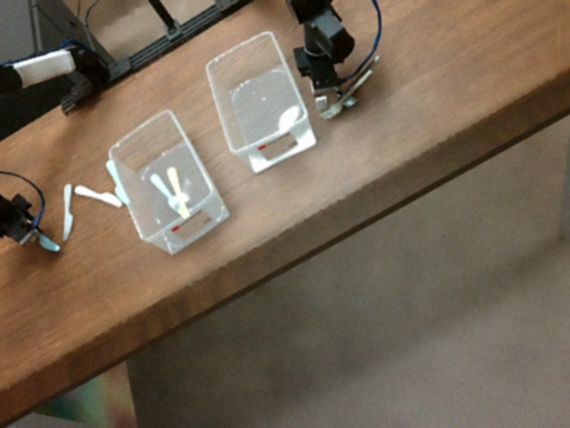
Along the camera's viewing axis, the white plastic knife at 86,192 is 1.37 m out.
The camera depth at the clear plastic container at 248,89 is 1.33 m.
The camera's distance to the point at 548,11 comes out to 1.11 m.
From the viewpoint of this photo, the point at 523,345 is 1.52 m away.
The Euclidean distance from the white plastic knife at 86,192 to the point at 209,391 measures 0.85 m.
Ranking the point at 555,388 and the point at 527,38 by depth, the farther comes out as the point at 555,388.
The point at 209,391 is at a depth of 1.83 m.
